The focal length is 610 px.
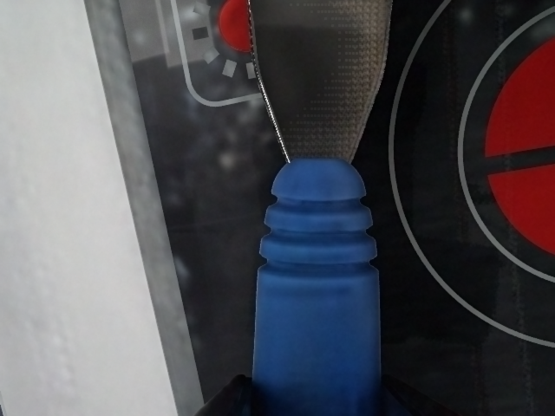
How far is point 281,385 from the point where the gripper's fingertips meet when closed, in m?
0.013

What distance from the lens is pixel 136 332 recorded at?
14.5cm

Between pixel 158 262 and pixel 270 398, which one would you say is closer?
pixel 270 398

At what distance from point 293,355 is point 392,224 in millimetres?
50

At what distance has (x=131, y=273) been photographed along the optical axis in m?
0.143

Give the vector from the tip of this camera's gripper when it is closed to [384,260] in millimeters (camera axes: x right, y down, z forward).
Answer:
(19, -20, 30)

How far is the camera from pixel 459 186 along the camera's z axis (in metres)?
0.130

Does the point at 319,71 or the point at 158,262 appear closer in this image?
the point at 319,71

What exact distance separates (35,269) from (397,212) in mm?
86

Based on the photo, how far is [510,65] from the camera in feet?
0.412

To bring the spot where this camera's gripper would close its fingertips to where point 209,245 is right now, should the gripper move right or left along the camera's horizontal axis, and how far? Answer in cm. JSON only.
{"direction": "left", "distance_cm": 2.0}

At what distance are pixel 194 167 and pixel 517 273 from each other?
0.244ft

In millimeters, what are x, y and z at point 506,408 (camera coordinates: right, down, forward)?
(52, 46, 137)

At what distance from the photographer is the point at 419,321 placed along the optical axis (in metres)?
0.135

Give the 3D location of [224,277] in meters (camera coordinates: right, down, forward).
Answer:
(-0.012, 0.016, 0.137)

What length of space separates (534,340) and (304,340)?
0.069 meters

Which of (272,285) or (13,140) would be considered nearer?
(272,285)

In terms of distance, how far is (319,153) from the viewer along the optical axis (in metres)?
0.096

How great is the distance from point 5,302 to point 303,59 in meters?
0.097

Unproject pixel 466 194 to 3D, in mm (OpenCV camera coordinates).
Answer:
(41, -3, 130)

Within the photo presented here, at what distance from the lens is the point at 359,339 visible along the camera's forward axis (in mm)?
92

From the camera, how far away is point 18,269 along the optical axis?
144 mm

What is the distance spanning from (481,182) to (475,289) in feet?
0.078

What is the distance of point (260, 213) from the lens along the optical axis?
13.4 cm

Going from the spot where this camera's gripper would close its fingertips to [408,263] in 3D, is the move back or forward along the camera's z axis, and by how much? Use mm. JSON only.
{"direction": "forward", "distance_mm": 30}
